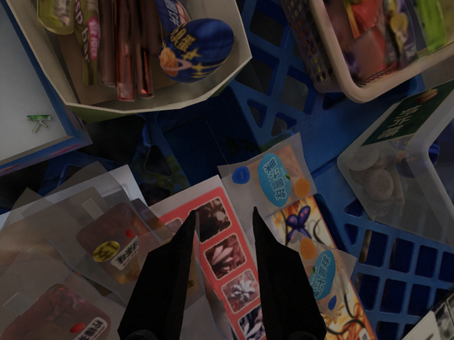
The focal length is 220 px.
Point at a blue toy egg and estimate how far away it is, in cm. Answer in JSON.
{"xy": [209, 39], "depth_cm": 16.9}
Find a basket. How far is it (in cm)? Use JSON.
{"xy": [361, 94], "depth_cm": 22.8}
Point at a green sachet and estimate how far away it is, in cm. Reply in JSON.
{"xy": [431, 19], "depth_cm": 26.6}
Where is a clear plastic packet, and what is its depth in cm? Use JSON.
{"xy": [65, 215], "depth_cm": 14.1}
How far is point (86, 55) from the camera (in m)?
0.181
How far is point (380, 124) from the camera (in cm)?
30.9
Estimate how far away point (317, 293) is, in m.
0.257
